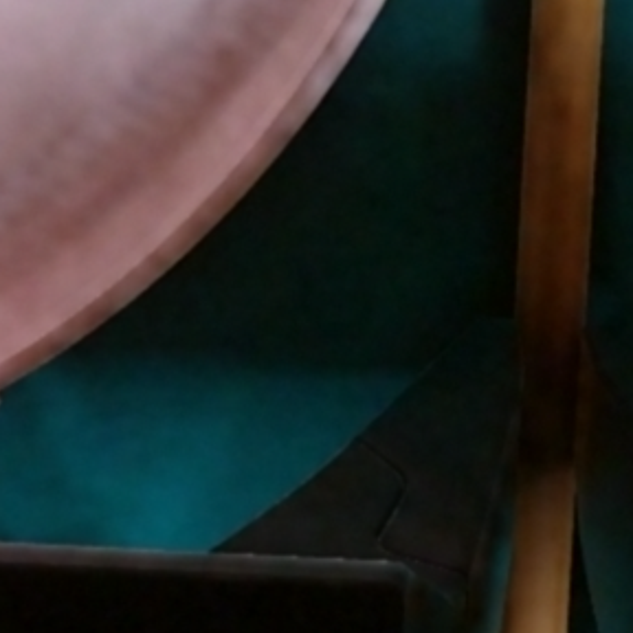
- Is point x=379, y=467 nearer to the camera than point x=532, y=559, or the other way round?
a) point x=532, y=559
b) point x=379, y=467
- b
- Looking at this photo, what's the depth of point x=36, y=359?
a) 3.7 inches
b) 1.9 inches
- a
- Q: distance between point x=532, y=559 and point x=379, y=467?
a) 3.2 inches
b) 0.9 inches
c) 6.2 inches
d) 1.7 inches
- d
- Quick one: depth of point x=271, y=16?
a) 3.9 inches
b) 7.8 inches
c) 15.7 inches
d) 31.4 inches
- a
